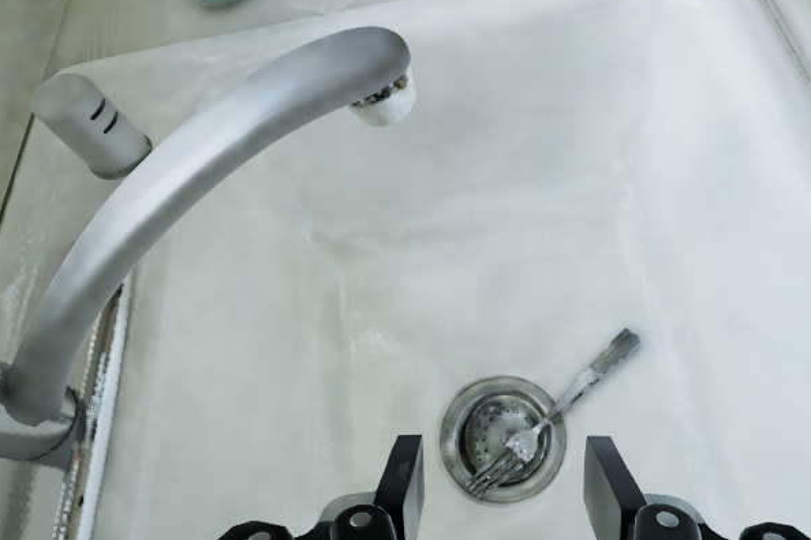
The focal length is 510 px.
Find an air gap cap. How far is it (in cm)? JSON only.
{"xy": [108, 142], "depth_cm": 34.2}
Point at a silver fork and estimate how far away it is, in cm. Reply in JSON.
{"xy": [609, 359], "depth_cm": 46.3}
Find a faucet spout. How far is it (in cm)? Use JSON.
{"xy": [58, 330], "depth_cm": 20.4}
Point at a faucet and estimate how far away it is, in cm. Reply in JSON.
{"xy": [23, 490], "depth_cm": 26.1}
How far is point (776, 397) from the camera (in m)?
0.331
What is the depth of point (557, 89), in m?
0.436
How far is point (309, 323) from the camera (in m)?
0.496
